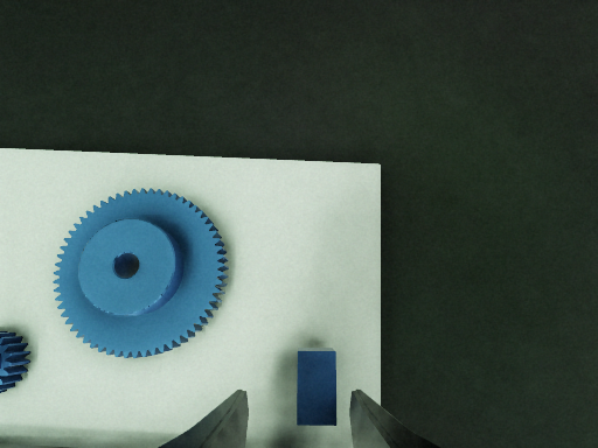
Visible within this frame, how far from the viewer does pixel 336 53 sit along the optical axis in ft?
0.61

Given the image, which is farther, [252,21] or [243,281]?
[252,21]

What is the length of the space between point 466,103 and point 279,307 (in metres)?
0.12

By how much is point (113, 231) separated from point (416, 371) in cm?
12.2

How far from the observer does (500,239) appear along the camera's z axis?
0.17 meters

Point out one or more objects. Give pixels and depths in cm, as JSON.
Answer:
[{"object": "blue block", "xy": [322, 389], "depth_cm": 12.1}, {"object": "large blue gear", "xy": [154, 268], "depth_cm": 13.6}]

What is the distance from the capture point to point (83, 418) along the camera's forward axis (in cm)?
14.4

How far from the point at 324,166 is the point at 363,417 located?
9.9 centimetres

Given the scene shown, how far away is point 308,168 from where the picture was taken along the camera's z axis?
0.17 meters

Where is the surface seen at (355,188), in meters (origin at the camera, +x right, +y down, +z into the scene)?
(0.023, -0.015, 0.163)

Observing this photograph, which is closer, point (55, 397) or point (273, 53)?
point (55, 397)

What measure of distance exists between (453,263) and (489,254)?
0.01 metres

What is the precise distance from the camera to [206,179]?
0.17m

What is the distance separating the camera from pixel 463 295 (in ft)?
0.52

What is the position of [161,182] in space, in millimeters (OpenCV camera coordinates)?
(-56, -17, 165)

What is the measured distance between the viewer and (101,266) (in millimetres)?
136

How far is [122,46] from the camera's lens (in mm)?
188
